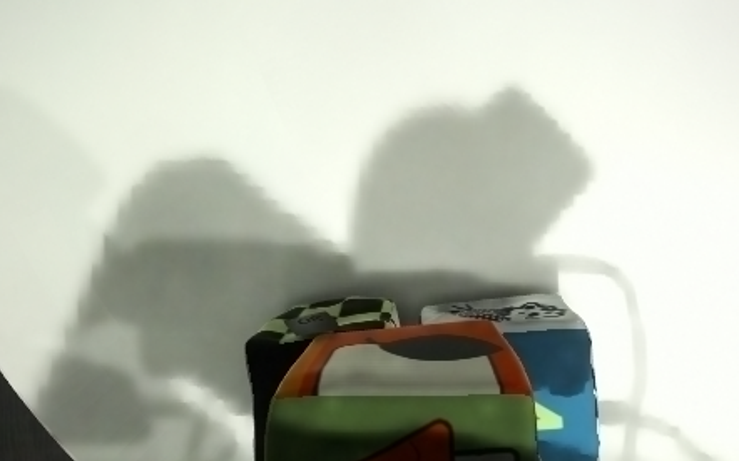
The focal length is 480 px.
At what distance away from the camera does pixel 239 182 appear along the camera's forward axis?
1.007 ft

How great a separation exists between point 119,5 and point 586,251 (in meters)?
0.323

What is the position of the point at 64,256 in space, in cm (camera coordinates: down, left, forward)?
(1.7, 19.0, 32.2)

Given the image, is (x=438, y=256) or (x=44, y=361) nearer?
(x=438, y=256)

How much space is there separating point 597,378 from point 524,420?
0.191 m

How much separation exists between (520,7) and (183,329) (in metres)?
0.289

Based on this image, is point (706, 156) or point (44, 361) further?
point (44, 361)

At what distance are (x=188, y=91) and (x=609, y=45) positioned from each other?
0.258 meters

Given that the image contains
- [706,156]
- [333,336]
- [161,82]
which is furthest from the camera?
[161,82]

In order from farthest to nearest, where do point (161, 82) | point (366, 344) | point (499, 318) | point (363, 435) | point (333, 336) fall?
point (161, 82) → point (499, 318) → point (333, 336) → point (366, 344) → point (363, 435)

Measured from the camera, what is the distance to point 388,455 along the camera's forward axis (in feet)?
0.427

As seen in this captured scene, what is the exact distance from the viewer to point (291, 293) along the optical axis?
1.001 ft

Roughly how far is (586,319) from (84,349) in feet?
1.040

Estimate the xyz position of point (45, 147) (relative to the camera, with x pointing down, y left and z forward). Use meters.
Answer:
(-0.051, 0.199, 0.321)

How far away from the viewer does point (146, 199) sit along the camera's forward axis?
0.314m

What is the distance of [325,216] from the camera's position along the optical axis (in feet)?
0.988

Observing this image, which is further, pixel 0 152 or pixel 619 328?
pixel 0 152

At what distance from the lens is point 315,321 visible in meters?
0.211

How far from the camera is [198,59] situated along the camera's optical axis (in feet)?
1.010

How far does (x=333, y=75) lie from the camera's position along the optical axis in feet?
0.978

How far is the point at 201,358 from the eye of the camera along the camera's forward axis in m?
0.313

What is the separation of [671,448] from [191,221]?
0.333 m

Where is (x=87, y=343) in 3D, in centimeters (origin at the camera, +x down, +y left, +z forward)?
(7.2, 17.7, 32.2)
